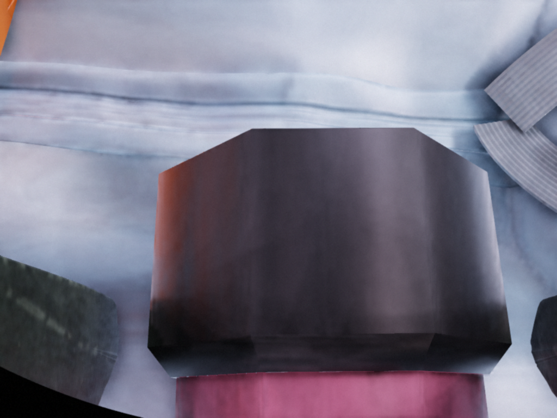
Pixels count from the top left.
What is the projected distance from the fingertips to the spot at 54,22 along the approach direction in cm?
9.6
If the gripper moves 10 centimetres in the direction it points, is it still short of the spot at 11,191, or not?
no
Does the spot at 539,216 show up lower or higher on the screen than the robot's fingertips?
higher
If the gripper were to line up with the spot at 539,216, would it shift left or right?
right
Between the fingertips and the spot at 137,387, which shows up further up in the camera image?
the fingertips
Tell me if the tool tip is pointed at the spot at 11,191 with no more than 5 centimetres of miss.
no
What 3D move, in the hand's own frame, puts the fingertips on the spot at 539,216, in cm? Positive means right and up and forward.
6.8, -1.2, 5.5
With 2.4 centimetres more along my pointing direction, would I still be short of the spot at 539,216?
yes
